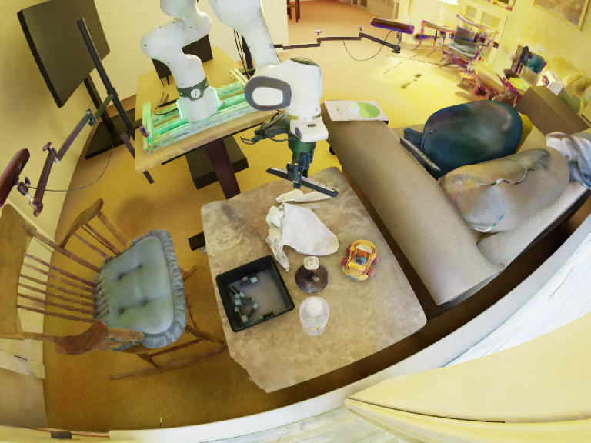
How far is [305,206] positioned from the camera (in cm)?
86.9

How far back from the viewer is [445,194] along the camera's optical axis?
27.26 inches

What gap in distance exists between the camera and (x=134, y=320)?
765 millimetres

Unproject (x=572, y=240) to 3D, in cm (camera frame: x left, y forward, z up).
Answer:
(-134.3, 77.5, -9.1)

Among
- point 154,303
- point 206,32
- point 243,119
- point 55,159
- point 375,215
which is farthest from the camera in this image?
point 375,215

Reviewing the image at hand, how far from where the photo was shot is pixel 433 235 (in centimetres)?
63.1

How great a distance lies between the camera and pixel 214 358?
3.654 feet

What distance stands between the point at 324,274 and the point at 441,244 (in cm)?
33.0

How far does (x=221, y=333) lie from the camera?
3.896 ft

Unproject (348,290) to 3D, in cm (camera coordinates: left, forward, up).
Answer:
(-14.8, 70.3, -19.0)

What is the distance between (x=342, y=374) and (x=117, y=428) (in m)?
1.23

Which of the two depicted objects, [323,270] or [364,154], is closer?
[323,270]

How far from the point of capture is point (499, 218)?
19.77 inches

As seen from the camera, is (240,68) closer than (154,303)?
No

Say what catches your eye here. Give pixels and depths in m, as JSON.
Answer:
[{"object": "book", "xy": [376, 112], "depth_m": 0.945}, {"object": "white crumpled cloth", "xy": [309, 237], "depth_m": 0.765}, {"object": "black container", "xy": [282, 303], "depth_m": 0.686}, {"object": "orange toy", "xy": [359, 251], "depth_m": 0.708}, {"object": "chair cushion", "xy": [121, 292], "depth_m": 0.833}, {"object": "black remote control", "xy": [327, 191], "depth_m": 0.722}]

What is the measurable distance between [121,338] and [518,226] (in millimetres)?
1188

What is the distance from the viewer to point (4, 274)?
1.519 ft

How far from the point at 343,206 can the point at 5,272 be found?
119.2 centimetres
